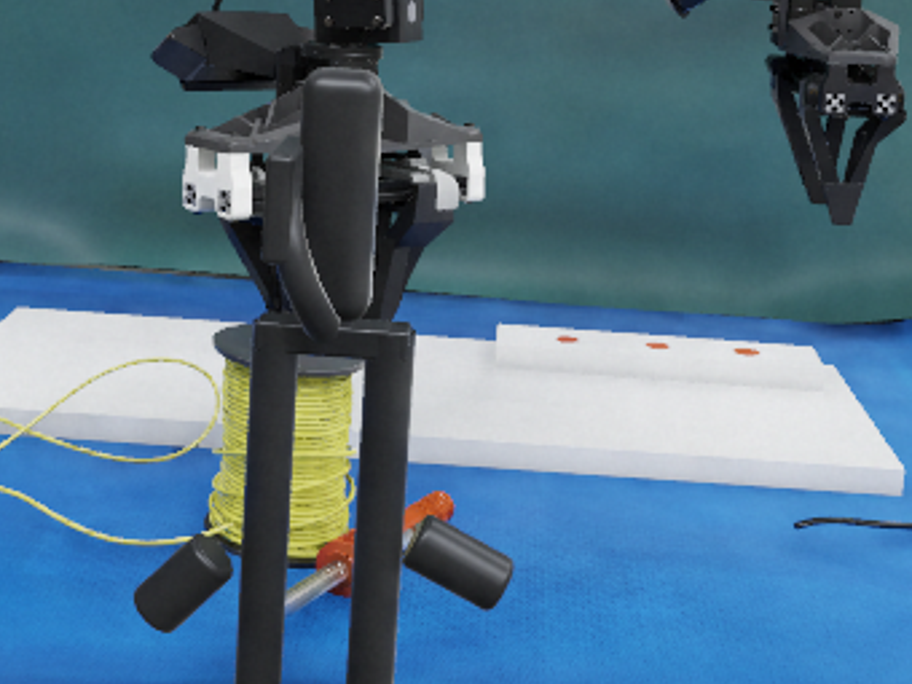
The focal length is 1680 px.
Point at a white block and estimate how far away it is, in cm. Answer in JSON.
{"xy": [722, 363], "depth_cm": 110.9}
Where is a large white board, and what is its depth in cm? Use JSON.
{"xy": [604, 419], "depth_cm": 101.6}
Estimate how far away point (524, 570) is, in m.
0.820
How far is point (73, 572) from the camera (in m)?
0.777
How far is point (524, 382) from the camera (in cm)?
108.2
